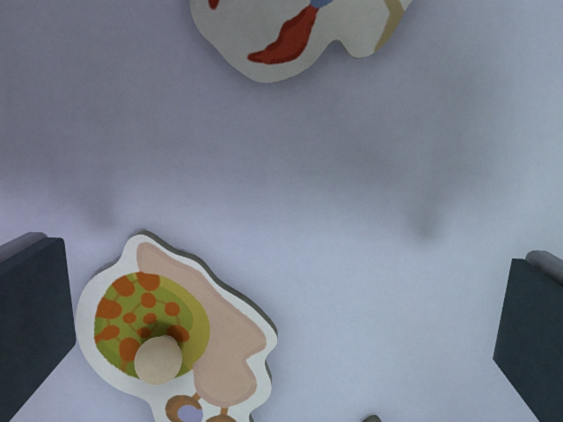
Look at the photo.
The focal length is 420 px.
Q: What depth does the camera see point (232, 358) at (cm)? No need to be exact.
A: around 12 cm
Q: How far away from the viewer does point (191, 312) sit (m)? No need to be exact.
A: around 0.12 m
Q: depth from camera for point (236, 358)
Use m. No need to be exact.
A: around 0.12 m
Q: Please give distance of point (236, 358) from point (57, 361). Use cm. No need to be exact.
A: around 6 cm
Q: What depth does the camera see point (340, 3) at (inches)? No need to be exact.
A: around 4 in
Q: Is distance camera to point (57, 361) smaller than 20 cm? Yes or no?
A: yes
